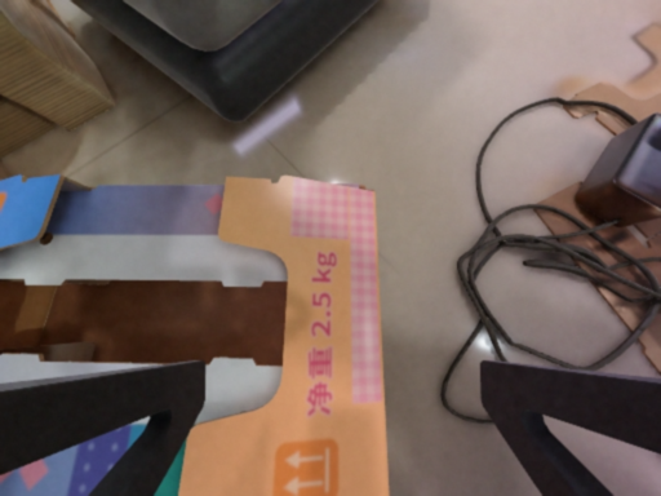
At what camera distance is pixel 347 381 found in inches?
6.07

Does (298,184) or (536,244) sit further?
(536,244)

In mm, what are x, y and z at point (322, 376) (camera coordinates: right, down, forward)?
(-6, 94, 153)

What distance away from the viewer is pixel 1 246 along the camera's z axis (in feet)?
0.568

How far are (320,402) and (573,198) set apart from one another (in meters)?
0.398

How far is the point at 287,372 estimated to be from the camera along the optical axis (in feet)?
0.496

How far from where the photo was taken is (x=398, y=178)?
0.300 meters

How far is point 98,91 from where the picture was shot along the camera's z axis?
324 millimetres

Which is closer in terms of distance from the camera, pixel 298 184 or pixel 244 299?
pixel 298 184

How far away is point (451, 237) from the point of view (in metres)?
0.277

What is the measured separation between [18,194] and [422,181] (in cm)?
42.4

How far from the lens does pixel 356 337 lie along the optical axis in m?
0.162

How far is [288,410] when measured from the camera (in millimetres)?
146

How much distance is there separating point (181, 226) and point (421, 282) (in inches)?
10.60

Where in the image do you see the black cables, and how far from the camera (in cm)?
(653, 311), 23.8 cm

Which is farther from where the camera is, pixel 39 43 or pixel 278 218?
pixel 39 43

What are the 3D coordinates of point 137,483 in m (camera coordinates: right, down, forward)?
(-0.041, 0.050, 0.045)

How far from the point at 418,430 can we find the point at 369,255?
206 millimetres
